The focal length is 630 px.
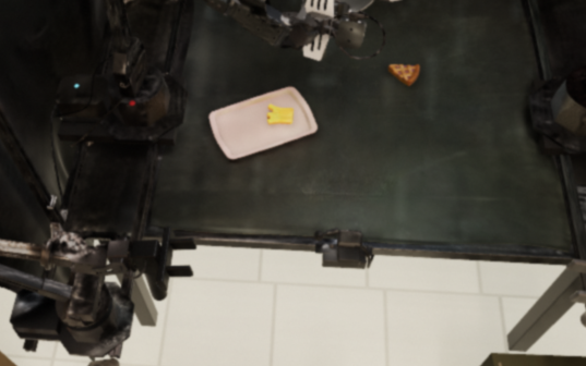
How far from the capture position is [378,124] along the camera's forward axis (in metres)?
1.46

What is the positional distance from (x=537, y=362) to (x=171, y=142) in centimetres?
92.3

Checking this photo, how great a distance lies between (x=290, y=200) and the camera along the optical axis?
134.6 centimetres

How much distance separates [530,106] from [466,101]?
0.428 feet

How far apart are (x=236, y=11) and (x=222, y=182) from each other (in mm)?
388

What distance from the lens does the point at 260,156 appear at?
55.52 inches

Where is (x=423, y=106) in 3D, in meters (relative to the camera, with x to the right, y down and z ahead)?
(0.285, -0.169, 1.493)

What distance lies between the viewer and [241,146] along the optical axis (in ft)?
4.66

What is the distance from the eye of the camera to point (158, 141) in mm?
1392

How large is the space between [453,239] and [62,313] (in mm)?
763

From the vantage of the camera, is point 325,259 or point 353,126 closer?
point 325,259

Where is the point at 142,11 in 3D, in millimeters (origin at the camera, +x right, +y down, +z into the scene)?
(-400, -454, 1674)

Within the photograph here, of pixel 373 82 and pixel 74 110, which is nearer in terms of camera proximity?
pixel 74 110

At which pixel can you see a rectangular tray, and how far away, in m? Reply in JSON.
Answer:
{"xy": [242, 125], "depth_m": 1.454}

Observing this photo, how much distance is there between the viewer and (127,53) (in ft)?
4.17

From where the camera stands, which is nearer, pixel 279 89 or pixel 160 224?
pixel 160 224

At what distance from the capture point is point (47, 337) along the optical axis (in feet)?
3.71

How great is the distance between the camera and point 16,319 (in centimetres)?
112.2
